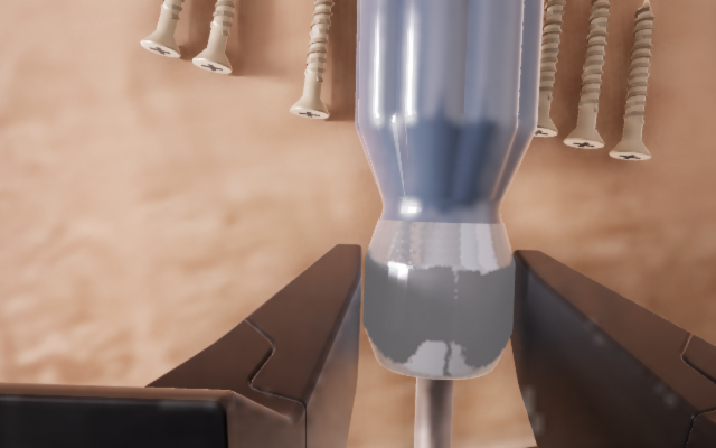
1. Along the viewing direction, how far away is the metal screw at (172, 10)? Round it.
12 cm
2. Does pixel (354, 317) appear closer to the camera than pixel (212, 348) in this picture?
No
3. What's the depth of the blue handled screwdriver at (431, 267) in this frame? Round it.
9 cm
4. Say whether pixel (406, 295) sits closer to the lens than pixel (592, 119) does.
Yes
5. How far does pixel (498, 25) lie from the point of view of this shot? Round it.
9 cm
